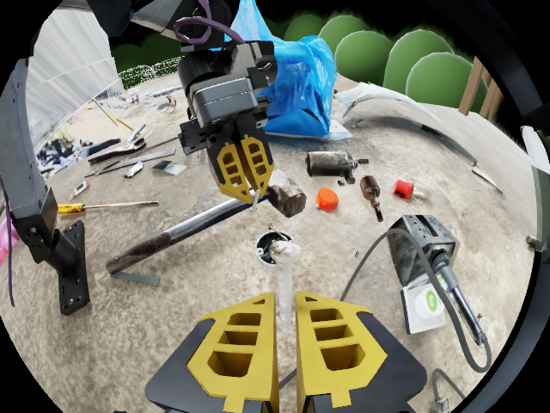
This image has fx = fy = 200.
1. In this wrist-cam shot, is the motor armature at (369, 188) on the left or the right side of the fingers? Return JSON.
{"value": "right"}
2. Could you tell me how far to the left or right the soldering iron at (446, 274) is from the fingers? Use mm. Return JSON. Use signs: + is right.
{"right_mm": 203}
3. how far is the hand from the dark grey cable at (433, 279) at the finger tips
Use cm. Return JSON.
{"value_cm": 12.5}
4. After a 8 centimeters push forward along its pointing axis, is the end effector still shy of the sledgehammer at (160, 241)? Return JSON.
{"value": true}
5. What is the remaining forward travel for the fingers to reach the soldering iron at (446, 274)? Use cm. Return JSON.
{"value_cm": 6.9}
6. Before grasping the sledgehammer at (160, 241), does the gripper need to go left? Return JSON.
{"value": true}
